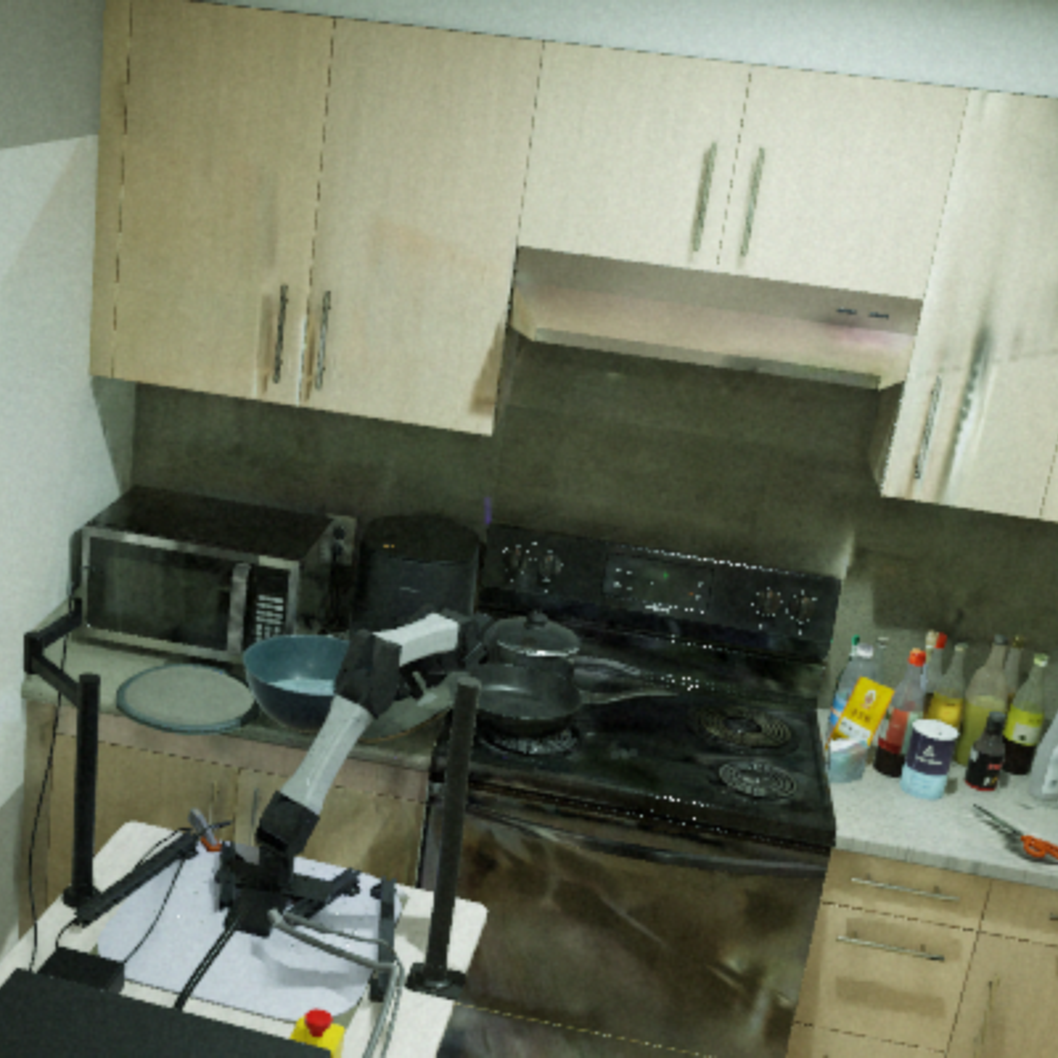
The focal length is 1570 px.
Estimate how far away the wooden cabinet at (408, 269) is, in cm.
305.6
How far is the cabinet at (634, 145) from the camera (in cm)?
287.6
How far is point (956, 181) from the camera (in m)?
2.88
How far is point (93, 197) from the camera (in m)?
3.19
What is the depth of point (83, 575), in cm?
336.9
